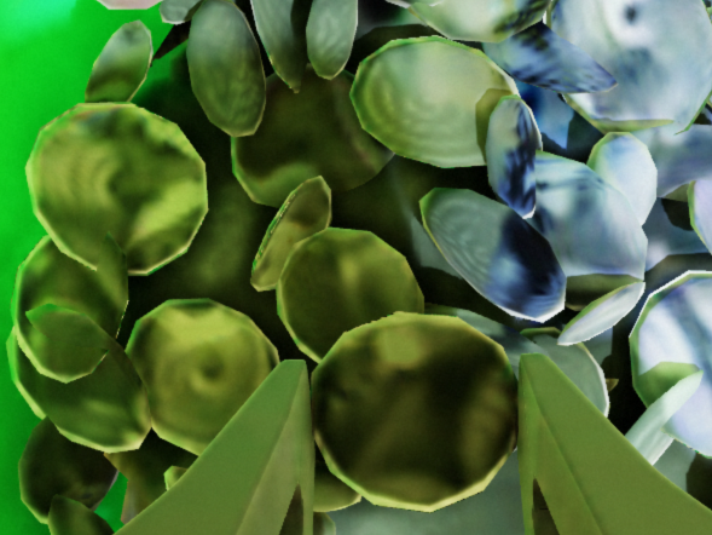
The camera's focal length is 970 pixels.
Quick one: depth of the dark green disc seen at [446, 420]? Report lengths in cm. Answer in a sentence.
The dark green disc seen at [446, 420] appears at a camera distance of 11.8 centimeters.
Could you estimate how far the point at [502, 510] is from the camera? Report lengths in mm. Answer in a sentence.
The distance from the camera to the point at [502, 510] is 157 millimeters.
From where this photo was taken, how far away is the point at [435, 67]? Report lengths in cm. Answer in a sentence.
Relative to the camera, the point at [435, 67] sits at a depth of 14.5 centimeters.
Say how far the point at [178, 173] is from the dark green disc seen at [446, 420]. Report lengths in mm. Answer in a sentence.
The Euclidean distance from the point at [178, 173] to the dark green disc seen at [446, 420] measures 55 millimeters.
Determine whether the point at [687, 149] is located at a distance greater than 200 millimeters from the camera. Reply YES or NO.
NO
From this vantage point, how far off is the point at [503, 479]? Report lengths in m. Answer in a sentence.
The z-distance from the camera to the point at [503, 479] is 0.156 meters.
